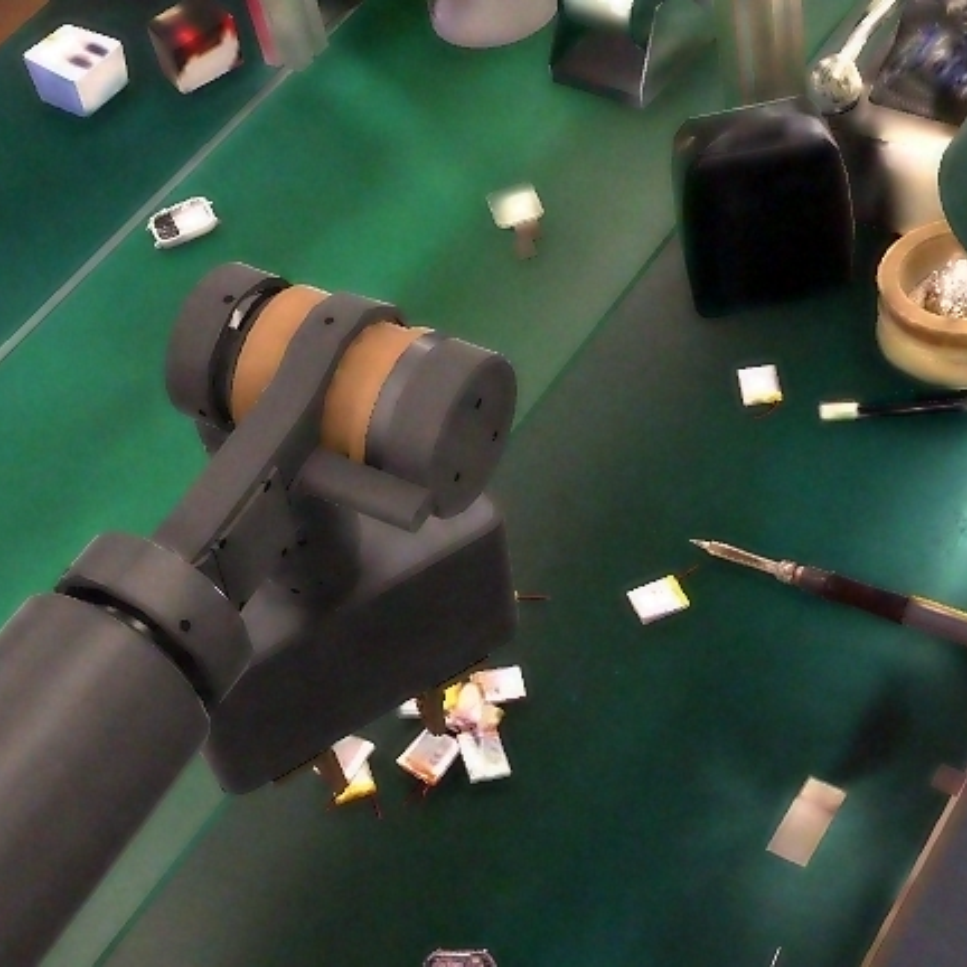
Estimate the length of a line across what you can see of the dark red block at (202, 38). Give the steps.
Physical size ≈ 6.8 cm
Edge pixels: (159, 62), (232, 22)
Size in pixels = √((232 − 159)² + (62 − 22)²) = 83 px
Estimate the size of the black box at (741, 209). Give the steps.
Physical size ≈ 10.0 cm
Edge pixels: (676, 223), (848, 187)
Size in pixels = √((848 − 676)² + (223 − 187)²) = 176 px
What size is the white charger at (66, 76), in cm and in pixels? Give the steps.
Physical size ≈ 7.7 cm
Edge pixels: (41, 98), (113, 38)
Size in pixels = √((113 − 41)² + (98 − 38)²) = 94 px
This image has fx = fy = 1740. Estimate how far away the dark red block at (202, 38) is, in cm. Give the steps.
Distance from the camera = focal length × physical size ÷ size in pixels = 1740 × 6.8 ÷ 83 = 142.6 cm
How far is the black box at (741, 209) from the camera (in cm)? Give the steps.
Distance from the camera = focal length × physical size ÷ size in pixels = 1740 × 10.0 ÷ 176 = 98.9 cm
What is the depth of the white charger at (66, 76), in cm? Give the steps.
Distance from the camera = focal length × physical size ÷ size in pixels = 1740 × 7.7 ÷ 94 = 142.5 cm
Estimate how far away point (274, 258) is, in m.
1.208
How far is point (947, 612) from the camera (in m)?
0.886
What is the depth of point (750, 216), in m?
1.016
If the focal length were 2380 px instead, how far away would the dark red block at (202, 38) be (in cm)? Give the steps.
Distance from the camera = focal length × physical size ÷ size in pixels = 2380 × 6.8 ÷ 83 = 195.0 cm
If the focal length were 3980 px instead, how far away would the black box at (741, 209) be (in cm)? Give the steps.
Distance from the camera = focal length × physical size ÷ size in pixels = 3980 × 10.0 ÷ 176 = 226.1 cm
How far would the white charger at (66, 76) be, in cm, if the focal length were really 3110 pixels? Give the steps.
Distance from the camera = focal length × physical size ÷ size in pixels = 3110 × 7.7 ÷ 94 = 254.8 cm
